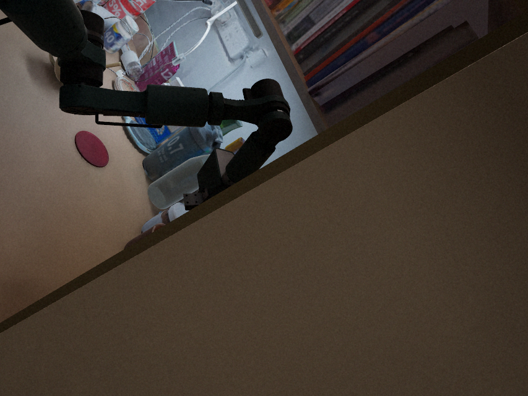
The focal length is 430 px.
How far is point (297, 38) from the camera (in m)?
0.92
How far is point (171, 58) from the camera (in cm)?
124.1
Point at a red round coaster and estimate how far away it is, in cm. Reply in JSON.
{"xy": [85, 147], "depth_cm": 95.4}
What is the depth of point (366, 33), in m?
0.81
